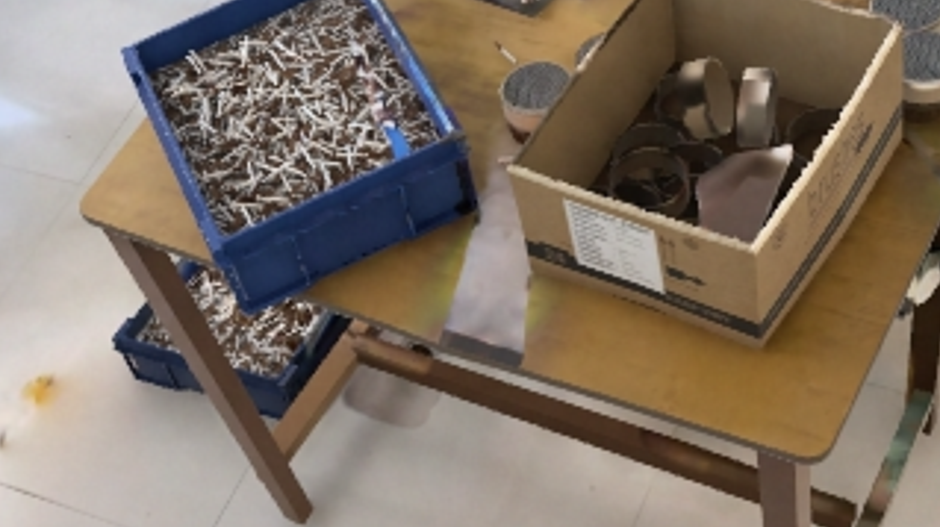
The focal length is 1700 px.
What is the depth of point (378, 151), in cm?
185.6
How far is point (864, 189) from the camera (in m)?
1.77
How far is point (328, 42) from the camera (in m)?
1.97
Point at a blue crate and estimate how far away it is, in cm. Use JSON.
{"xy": [275, 257], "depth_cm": 182.4}
